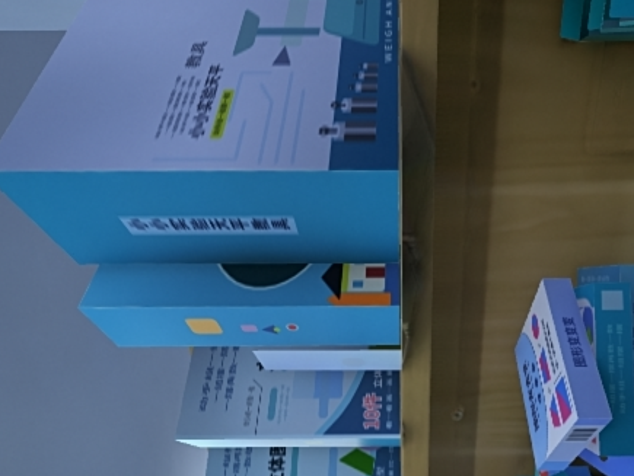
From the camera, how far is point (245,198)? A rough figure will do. 0.27 meters from the camera.
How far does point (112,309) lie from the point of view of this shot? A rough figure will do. About 0.32 meters.
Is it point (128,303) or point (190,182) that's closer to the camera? Looks like point (190,182).
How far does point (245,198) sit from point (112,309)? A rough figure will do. Somewhere around 0.13 meters.
